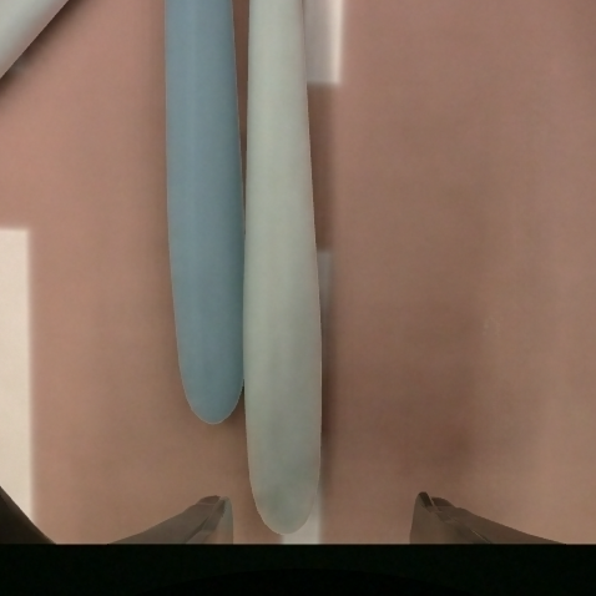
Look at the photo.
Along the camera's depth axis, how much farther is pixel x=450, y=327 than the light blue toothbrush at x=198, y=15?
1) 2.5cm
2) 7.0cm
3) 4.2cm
1
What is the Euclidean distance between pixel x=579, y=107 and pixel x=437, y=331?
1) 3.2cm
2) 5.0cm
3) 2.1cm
2
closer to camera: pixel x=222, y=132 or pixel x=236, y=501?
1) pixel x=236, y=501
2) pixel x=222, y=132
2
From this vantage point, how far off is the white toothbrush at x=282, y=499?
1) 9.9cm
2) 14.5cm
2
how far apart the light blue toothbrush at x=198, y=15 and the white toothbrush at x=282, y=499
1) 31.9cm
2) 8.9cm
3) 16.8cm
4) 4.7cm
2
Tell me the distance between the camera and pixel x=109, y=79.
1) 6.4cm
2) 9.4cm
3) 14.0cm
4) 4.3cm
3
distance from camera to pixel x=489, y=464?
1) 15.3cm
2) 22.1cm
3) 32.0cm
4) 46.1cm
1
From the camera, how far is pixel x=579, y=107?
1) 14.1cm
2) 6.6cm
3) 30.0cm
1
